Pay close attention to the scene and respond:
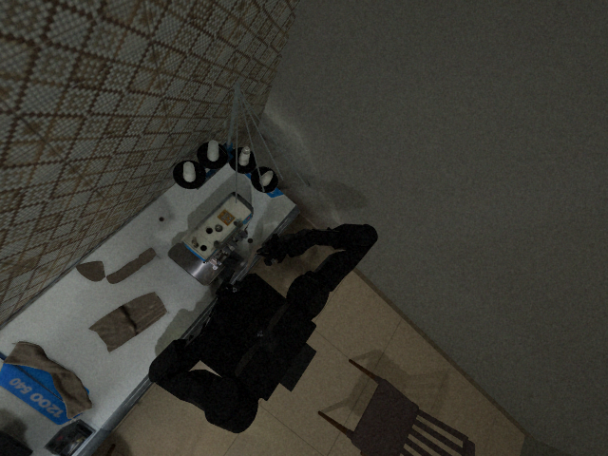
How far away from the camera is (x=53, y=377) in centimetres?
103.1

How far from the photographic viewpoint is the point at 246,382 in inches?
31.91

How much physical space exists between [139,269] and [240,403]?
740 millimetres

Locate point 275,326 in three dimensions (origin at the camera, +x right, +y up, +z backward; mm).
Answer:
(-87, -306, -874)

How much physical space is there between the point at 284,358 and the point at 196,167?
84.7 cm

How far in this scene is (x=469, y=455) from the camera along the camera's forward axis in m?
1.471

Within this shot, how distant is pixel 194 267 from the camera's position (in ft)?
3.877

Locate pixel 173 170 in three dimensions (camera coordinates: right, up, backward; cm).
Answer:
(-54.6, 24.0, -117.6)

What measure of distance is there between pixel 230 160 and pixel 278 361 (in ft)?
2.877

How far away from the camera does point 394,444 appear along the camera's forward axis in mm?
1718

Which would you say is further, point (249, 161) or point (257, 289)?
point (257, 289)

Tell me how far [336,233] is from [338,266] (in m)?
0.132

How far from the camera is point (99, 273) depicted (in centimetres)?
115.3

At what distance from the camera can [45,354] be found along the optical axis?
103.8 centimetres

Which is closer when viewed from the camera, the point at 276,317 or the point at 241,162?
the point at 276,317

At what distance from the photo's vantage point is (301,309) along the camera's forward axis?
0.935m

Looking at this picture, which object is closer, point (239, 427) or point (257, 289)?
point (239, 427)
